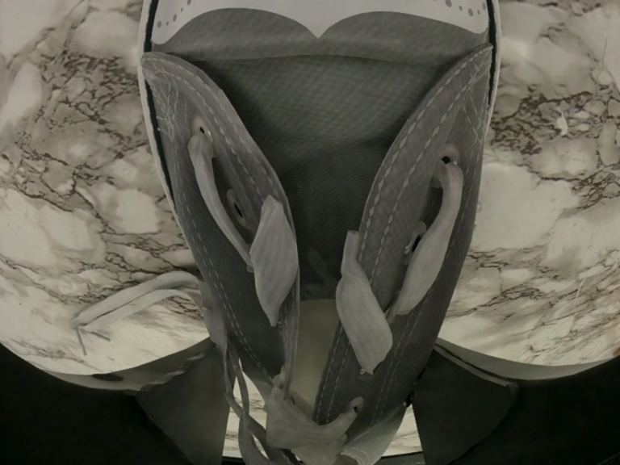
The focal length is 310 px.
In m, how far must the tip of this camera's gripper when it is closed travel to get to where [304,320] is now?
0.008

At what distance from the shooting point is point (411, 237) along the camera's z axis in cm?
5.7

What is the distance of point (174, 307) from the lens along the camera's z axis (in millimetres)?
144

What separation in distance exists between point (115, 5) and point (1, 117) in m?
0.077

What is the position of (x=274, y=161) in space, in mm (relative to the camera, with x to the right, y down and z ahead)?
(-8, -16, 68)

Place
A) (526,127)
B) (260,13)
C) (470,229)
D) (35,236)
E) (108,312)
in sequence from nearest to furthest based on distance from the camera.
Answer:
1. (260,13)
2. (470,229)
3. (526,127)
4. (35,236)
5. (108,312)

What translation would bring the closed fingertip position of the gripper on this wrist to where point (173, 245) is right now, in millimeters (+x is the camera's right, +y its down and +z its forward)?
(-61, -32, 3)

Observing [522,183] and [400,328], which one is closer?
[400,328]

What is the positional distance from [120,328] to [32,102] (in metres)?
0.133

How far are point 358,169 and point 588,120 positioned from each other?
109 millimetres

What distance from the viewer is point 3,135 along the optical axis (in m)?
0.086

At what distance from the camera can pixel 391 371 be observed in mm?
83

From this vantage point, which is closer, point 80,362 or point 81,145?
point 81,145

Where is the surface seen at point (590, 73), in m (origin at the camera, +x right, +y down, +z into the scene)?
(0.108, -0.061, 0.075)

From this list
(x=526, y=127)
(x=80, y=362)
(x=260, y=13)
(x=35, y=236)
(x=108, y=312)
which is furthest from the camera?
(x=80, y=362)

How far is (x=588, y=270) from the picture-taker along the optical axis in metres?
0.136

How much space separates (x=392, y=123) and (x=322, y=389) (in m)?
0.058

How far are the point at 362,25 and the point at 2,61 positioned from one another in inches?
5.48

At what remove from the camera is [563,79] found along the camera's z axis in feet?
0.259

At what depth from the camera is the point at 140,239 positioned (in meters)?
0.119

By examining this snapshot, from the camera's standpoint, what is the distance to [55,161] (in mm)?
96

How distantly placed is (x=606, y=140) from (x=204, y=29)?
6.15 inches

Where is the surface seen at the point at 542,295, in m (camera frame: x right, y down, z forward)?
(0.135, 0.036, 0.145)

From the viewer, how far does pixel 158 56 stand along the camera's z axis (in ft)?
0.152

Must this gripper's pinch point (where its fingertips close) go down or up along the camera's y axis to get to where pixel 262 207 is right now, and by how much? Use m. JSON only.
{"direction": "up", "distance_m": 0.041}

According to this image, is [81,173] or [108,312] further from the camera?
[108,312]

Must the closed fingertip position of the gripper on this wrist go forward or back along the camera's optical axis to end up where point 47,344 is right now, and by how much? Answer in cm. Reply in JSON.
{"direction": "forward", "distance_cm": 6.2}
